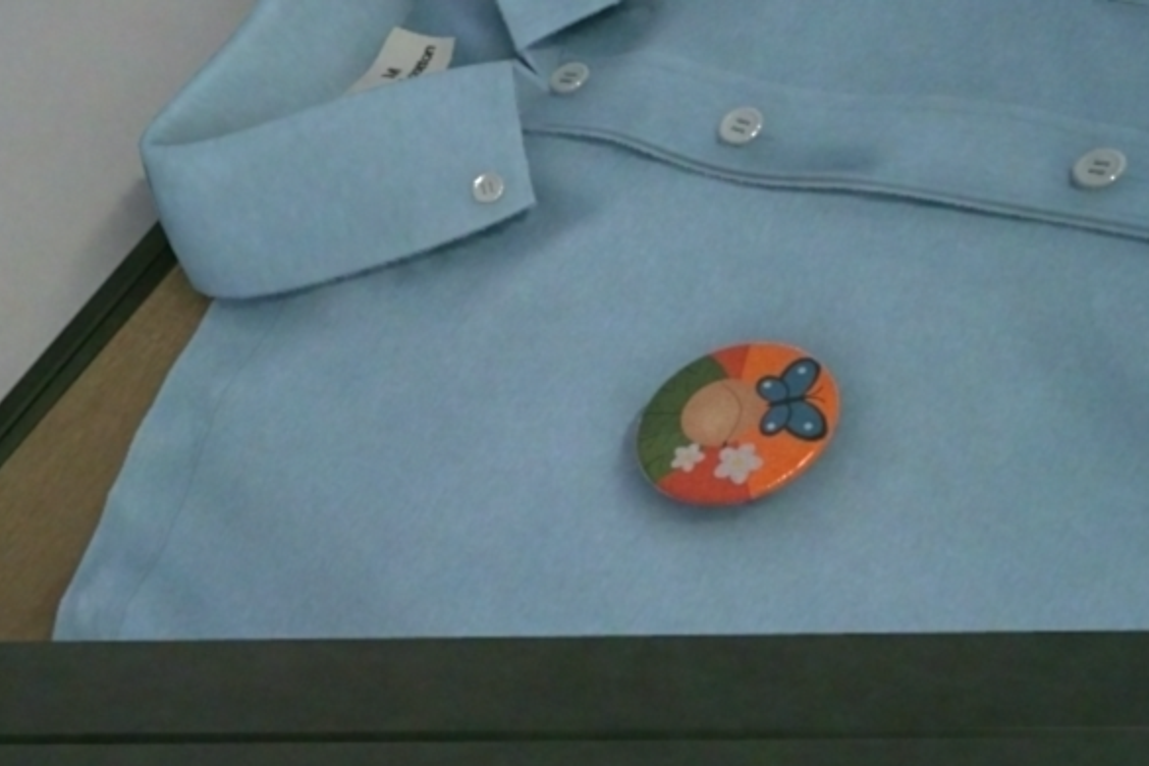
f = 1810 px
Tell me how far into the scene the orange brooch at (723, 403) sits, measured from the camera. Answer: That's 37.7 cm.
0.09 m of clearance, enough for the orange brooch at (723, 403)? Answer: yes
